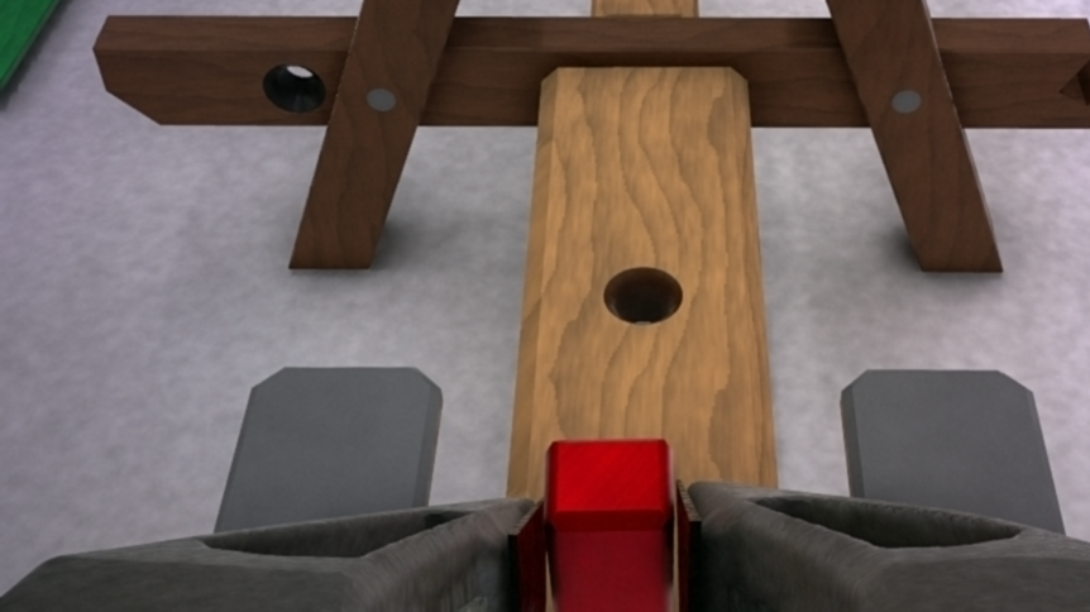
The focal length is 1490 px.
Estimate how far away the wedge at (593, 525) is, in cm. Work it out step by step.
Actual span ≈ 1.2 cm
Opposite edges: (543, 525), (674, 525)
Span in the image = 674 - 543 = 131 px
Distance = focal length * actual span / span in the image = 1490 * 1.2 / 131 = 13.6 cm
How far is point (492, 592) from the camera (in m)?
0.123
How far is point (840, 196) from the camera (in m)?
0.308
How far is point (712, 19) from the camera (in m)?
0.264
